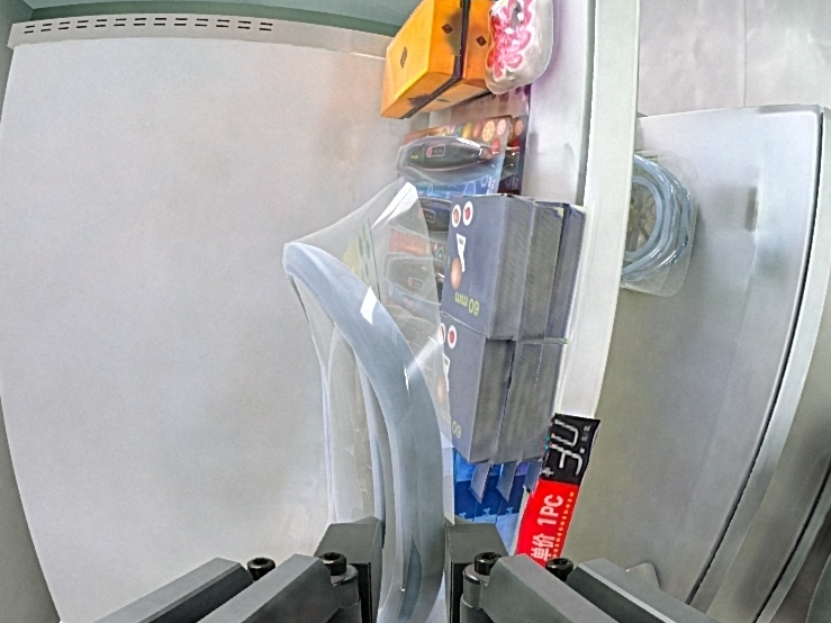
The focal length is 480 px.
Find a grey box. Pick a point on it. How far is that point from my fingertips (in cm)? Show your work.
Where the fingertips would meet: at (412, 516), depth: about 15.1 cm
Grey box: at (549, 241), depth: about 26.2 cm
Ahead = object depth - fingertip depth = 26.2 - 15.1 = 11.1 cm
Right of the fingertips: about 7.7 cm
Down from the fingertips: about -11.8 cm
Distance = sqrt(ahead^2 + right^2 + down^2) = sqrt(11.1^2 + 7.7^2 + (-11.8)^2) = 17.9 cm
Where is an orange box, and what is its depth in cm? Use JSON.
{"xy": [437, 56], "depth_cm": 33.7}
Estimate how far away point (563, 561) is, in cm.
8.0
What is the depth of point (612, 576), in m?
0.063
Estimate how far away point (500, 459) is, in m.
0.299
